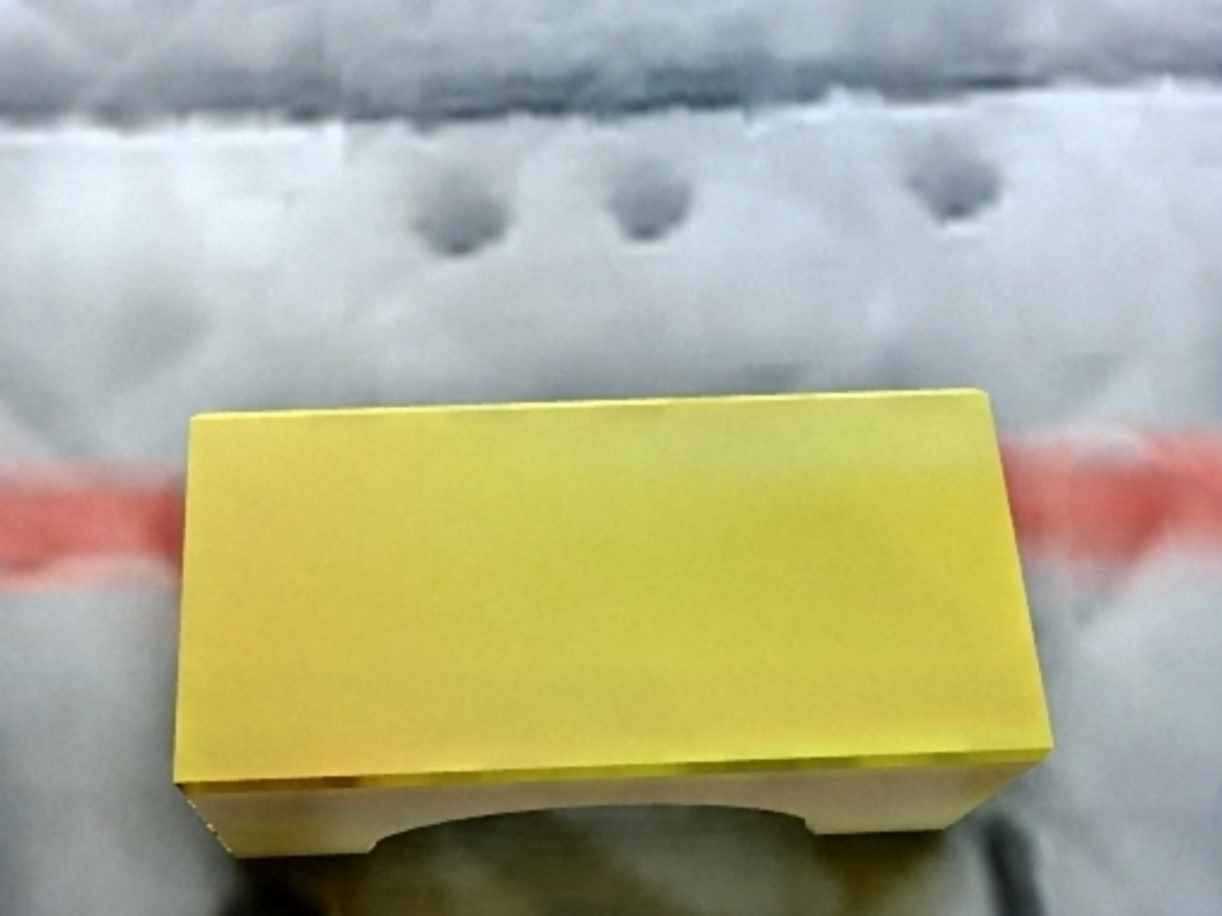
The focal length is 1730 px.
Tell me how far into the scene the yellow block sits, measured from the camera. In millimetres, please.
approx. 117 mm
Length of the yellow block (longest side) (millimetres)?
approx. 59 mm
Looking at the yellow block, how wide is it (millimetres)?
approx. 28 mm
